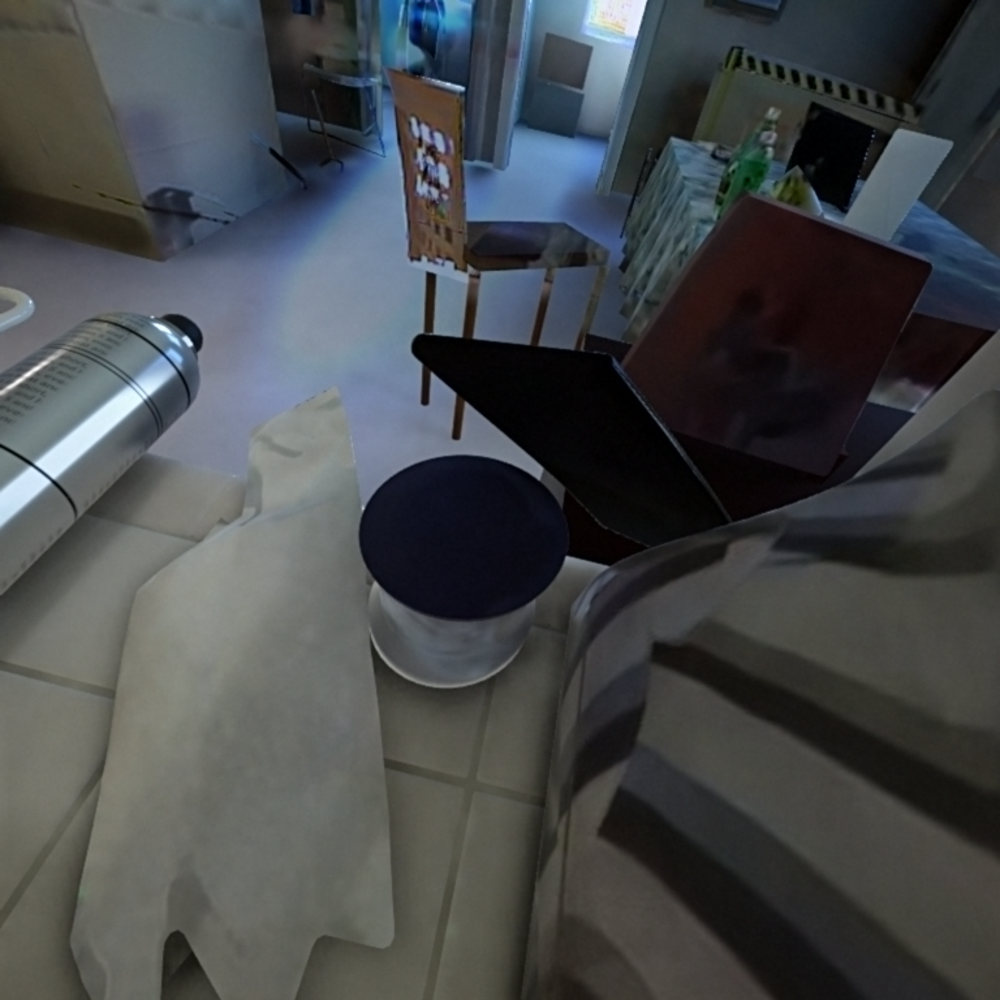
[INFO] measured depth of the dark-topped whitish cylinder located at column 478, row 597: 13 centimetres
[INFO] the dark-topped whitish cylinder located at column 478, row 597 max extent: 8 centimetres
[INFO] required jaw opening for the dark-topped whitish cylinder located at column 478, row 597: 5 centimetres
